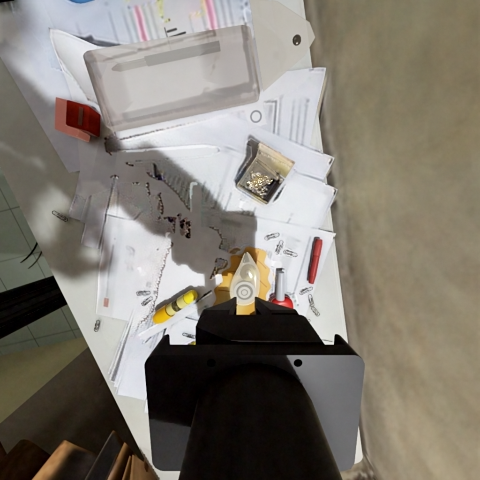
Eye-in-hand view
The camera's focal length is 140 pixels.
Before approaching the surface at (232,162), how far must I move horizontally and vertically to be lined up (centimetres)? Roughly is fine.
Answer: Left 2 cm; up 18 cm
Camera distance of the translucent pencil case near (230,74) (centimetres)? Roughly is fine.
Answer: 16 cm
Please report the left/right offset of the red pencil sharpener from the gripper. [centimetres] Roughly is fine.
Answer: Left 20 cm
